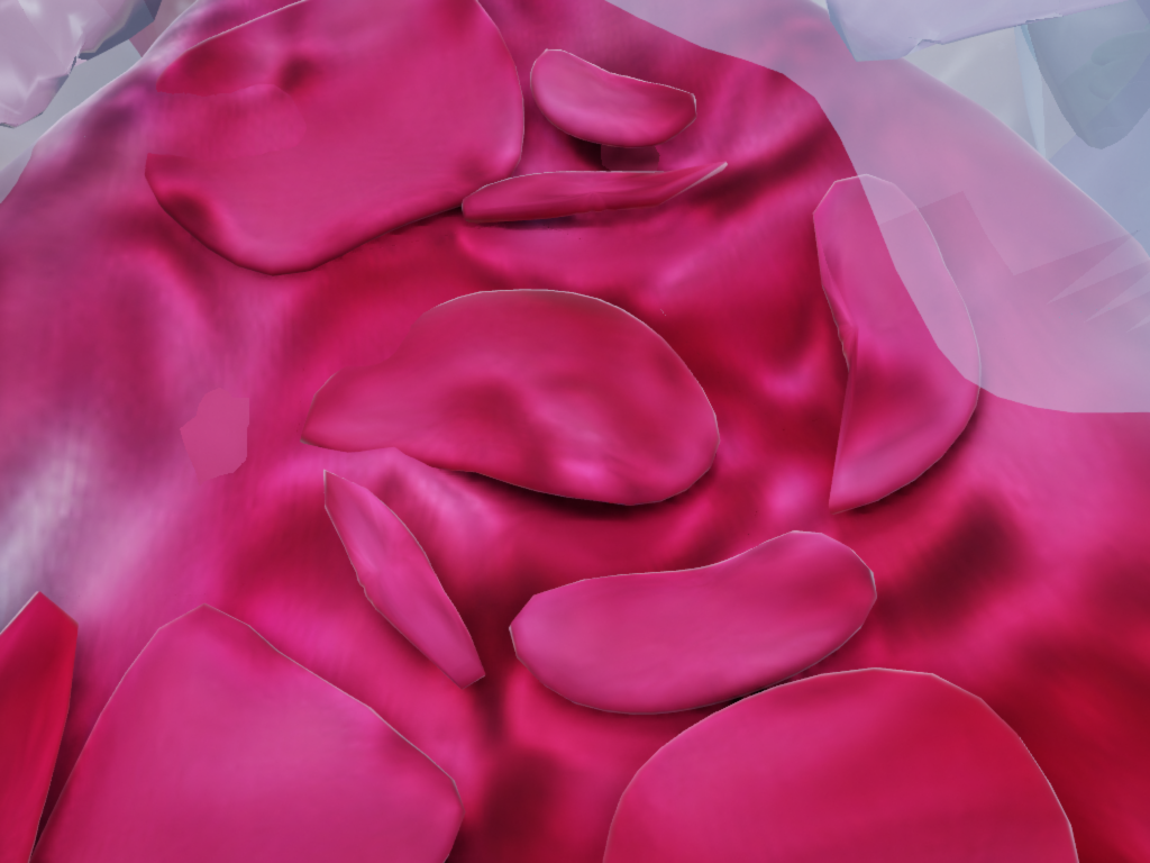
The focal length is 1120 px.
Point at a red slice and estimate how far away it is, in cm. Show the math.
Location: (607, 427)
Edges: (388, 358), (717, 424)
Size in pixels = sqrt((717 - 388)**2 + (424 - 358)**2) = 336 px
Actual size ~ 5.4 cm
Distance = focal length * actual size / size in pixels = 1120 * 5.4 / 336 = 18.0 cm
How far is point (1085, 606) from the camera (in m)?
0.144
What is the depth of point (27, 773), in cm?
14.0
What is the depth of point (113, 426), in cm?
17.4
